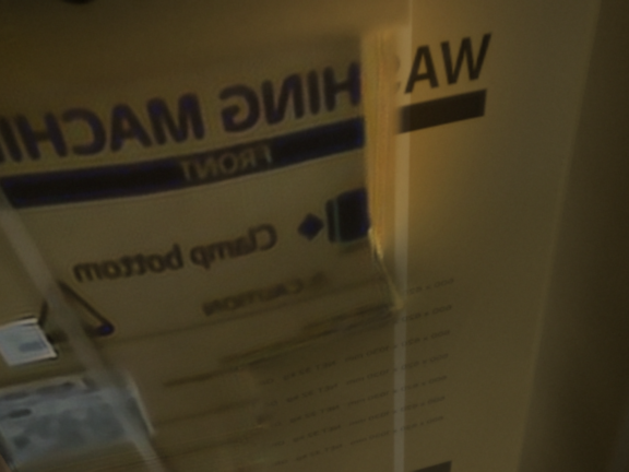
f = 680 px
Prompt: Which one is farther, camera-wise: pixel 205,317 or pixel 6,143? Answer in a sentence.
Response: The more distant is pixel 205,317.

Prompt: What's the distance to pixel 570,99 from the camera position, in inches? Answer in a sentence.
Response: Pixel 570,99 sits about 23.9 inches away.

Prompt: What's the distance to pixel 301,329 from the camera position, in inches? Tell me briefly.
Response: Close to 28.2 inches.

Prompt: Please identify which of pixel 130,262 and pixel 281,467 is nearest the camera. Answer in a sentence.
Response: I'd say pixel 130,262.

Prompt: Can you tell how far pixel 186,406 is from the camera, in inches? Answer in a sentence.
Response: The depth is 29.8 inches.

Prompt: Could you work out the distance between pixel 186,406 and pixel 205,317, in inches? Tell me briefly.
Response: Straight line: 5.4 inches.

